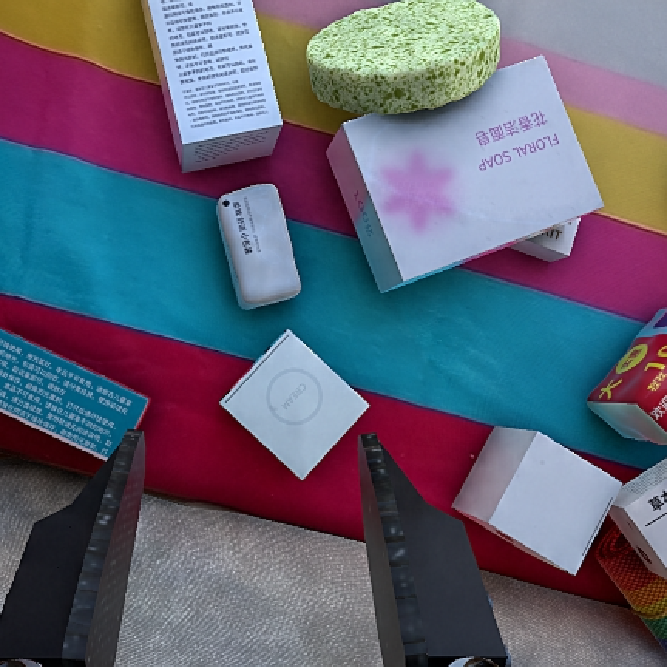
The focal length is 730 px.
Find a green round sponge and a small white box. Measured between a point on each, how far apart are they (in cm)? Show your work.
Green round sponge: pixel (388, 65), depth ~ 27.1 cm
Small white box: pixel (320, 405), depth ~ 28.2 cm
Gap across the image ~ 13.0 cm
Depth gap = 28.2 - 27.1 = 1.1 cm
Straight-line distance = sqrt(gap across the image**2 + depth gap**2) = sqrt(13.0**2 + 1.1**2) = 13.0 cm
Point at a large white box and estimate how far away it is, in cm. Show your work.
Location: (480, 158)
Edges: (349, 213), (572, 129)
Apparent span = sqrt((572 - 349)**2 + (213 - 129)**2) = 238 px
Real span ~ 9.3 cm
Distance = focal length * real span / apparent span = 730 * 9.3 / 238 = 28.5 cm
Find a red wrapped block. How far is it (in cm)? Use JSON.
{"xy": [638, 388], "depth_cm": 29.5}
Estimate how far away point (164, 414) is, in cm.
31.2
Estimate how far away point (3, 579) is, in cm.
28.8
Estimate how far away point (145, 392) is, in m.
0.311
